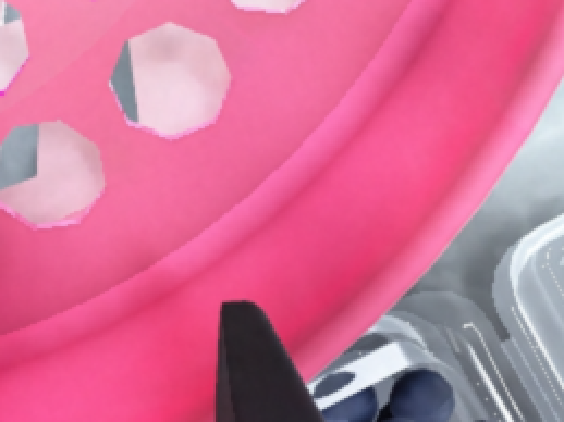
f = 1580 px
depth of the spot at pixel (321, 7) (inches): 7
deeper object, the spot at pixel (59, 138) vs the spot at pixel (286, 175): spot at pixel (59, 138)
range the spot at pixel (59, 138) to the spot at pixel (64, 214) (inches): 1
larger camera distance the spot at pixel (186, 407) or the spot at pixel (64, 214): spot at pixel (64, 214)
camera range to the spot at pixel (340, 190) (inches): 7
the spot at pixel (310, 185) camera range (inches): 7
